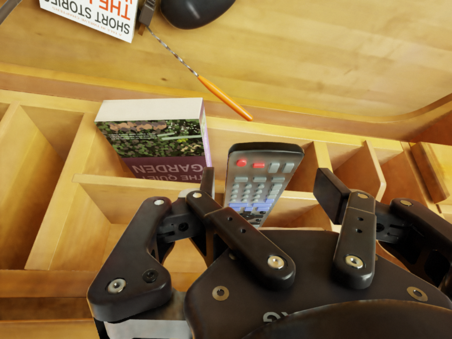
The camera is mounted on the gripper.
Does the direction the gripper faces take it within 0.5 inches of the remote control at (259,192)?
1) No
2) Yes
1

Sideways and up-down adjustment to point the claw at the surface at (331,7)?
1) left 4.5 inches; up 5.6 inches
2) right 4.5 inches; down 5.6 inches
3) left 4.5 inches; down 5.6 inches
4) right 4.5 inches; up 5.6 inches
4

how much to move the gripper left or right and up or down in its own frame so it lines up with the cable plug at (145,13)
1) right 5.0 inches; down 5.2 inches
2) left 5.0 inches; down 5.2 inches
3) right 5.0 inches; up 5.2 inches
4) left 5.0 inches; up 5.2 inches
4

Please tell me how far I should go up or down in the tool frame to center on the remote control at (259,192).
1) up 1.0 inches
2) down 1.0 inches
2

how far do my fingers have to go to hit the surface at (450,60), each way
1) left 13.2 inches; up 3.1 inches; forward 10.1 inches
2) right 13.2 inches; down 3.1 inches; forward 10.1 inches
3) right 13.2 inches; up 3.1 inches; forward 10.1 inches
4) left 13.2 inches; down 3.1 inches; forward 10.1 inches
3

